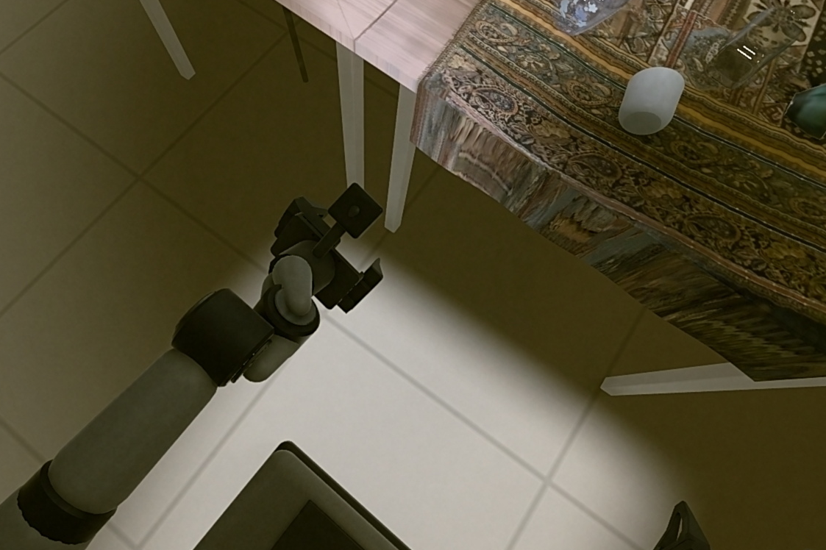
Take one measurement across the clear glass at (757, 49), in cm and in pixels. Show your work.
Real span ≈ 6.3 cm
Endpoints: (740, 31), (769, 62)
Apparent span = √((769 − 740)² + (62 − 31)²) = 42 px
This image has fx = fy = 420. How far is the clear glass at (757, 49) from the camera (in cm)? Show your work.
Distance = focal length × real span ÷ apparent span = 420 × 6.3 ÷ 42 = 63.0 cm
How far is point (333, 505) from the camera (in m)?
0.98
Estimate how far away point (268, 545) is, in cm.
94.7
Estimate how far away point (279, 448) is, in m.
1.09
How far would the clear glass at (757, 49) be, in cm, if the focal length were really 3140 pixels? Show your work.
Distance = focal length × real span ÷ apparent span = 3140 × 6.3 ÷ 42 = 471.0 cm
